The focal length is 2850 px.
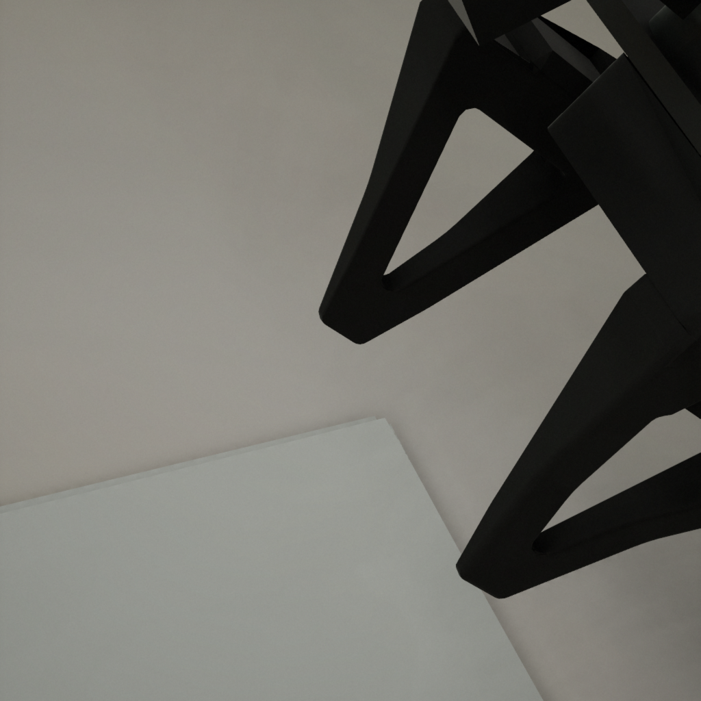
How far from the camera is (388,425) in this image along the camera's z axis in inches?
32.22

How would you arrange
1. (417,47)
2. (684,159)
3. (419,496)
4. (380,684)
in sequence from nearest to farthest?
(684,159) < (417,47) < (380,684) < (419,496)

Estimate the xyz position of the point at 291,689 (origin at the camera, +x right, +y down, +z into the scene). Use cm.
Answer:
(-1.5, 8.8, 74.1)

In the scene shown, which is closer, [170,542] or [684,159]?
[684,159]

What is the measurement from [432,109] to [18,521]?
0.762 feet

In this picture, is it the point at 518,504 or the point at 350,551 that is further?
the point at 350,551

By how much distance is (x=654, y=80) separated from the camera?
1.832 ft

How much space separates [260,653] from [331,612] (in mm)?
24

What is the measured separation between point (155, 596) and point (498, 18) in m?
0.292

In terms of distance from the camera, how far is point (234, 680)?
744 mm

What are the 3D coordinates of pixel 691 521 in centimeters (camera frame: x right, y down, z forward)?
(6.9, 3.4, 57.5)

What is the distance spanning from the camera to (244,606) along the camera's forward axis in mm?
764

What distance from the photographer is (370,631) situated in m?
0.758

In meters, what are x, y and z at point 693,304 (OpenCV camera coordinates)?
(0.064, -0.009, 0.528)

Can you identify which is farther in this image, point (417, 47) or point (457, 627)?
point (457, 627)

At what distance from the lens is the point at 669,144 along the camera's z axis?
0.552 metres

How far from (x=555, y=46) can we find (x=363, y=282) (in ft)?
0.219

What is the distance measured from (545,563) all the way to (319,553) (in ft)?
0.682

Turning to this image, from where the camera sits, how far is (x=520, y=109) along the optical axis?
61.8 cm

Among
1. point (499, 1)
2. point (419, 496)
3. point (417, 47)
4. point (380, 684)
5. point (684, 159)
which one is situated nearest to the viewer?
point (499, 1)

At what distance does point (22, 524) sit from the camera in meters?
0.787

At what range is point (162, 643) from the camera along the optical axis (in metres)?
0.754

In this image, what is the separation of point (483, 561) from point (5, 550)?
0.240 m
